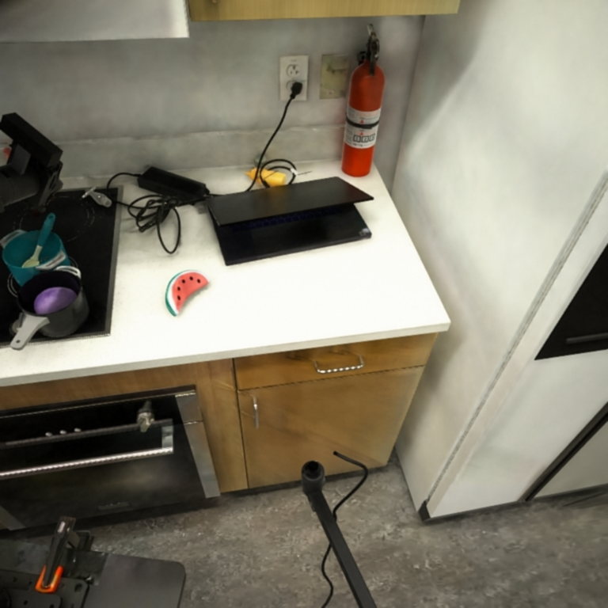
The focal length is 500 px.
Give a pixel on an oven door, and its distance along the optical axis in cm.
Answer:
[141,461], 125.7 cm

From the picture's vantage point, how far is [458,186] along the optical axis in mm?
1096

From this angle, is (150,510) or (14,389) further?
(150,510)

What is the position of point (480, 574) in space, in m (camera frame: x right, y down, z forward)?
(0.541, 0.831, 1.545)

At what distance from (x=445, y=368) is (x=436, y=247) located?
1.013 ft

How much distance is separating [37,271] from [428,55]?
978 millimetres

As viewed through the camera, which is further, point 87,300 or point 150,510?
point 150,510

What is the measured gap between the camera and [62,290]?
3.210 ft

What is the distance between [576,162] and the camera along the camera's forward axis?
2.412ft

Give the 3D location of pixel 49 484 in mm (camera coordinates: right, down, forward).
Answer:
(-638, 451, 1260)

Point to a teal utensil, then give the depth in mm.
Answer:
(42, 239), 1051 mm

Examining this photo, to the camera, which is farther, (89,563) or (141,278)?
(141,278)

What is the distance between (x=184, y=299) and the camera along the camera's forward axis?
1033mm

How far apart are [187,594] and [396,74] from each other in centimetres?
156.6

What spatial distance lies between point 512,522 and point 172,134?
1.58m

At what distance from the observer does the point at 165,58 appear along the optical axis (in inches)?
45.66

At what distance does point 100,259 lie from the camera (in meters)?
1.13

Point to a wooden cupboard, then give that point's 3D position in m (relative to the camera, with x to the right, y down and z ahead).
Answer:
[359,430], at (0.157, 0.355, 1.414)

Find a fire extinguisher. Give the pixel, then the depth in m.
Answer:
(362, 121), 1.252 m

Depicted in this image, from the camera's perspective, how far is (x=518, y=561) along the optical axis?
1.57 meters

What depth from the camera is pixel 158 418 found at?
112.2 cm

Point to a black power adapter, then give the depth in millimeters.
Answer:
[158, 182], 1283 millimeters
